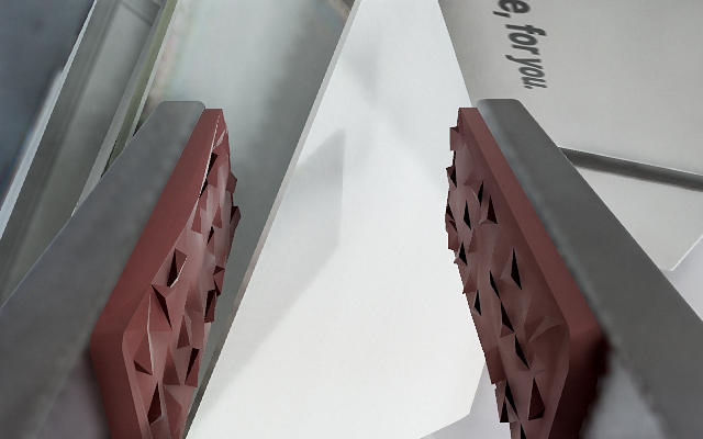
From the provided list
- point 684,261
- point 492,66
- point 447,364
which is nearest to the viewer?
point 492,66

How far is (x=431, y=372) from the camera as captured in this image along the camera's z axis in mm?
187

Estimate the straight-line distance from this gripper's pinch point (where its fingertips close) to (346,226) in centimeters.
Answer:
1.4

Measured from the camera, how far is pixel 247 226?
4.11 inches

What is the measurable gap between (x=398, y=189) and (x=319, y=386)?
1.39 inches

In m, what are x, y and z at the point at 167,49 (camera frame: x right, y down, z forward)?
(-0.024, -0.022, 0.079)

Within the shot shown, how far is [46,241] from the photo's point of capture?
95 millimetres

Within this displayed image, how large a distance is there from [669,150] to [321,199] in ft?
0.33

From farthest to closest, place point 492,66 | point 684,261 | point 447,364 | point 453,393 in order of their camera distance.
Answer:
point 684,261
point 453,393
point 447,364
point 492,66

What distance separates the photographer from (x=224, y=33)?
0.287 feet

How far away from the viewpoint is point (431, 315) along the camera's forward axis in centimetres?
16.2

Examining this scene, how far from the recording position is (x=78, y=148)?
95mm

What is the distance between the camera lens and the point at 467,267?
67mm

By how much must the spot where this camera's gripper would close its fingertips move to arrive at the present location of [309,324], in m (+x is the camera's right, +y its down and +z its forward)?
(-0.005, 0.021, 0.011)

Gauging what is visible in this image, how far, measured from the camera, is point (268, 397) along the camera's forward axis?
0.266 ft

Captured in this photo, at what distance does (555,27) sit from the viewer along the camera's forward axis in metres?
0.10

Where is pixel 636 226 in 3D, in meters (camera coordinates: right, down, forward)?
(0.100, 0.003, 0.213)

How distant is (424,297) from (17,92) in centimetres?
9.8

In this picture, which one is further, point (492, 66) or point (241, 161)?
point (492, 66)

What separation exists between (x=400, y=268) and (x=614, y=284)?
0.08 m

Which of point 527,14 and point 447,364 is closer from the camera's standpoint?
point 527,14

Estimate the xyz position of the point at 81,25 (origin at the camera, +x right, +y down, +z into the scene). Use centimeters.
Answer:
(-4.0, -2.9, 9.1)

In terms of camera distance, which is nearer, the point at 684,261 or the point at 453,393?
the point at 453,393

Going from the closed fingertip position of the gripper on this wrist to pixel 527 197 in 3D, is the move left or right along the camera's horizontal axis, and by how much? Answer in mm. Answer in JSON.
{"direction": "right", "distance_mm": 16}

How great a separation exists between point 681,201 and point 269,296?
135 millimetres

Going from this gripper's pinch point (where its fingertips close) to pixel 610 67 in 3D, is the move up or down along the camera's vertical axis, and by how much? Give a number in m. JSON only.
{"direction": "up", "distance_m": 0.020}

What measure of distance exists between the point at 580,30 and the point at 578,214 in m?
0.06
